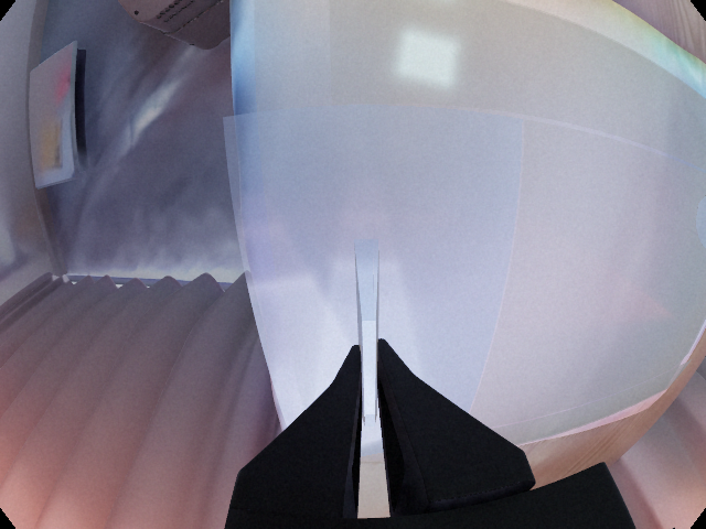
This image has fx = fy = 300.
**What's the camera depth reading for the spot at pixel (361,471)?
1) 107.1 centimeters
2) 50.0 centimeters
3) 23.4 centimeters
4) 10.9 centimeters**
3

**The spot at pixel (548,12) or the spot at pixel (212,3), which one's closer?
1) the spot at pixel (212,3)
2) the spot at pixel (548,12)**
2

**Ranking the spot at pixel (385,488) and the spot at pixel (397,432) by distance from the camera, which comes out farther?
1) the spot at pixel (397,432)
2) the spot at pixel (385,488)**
2

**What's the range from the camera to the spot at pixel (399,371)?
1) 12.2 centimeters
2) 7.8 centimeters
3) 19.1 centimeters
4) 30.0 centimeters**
2

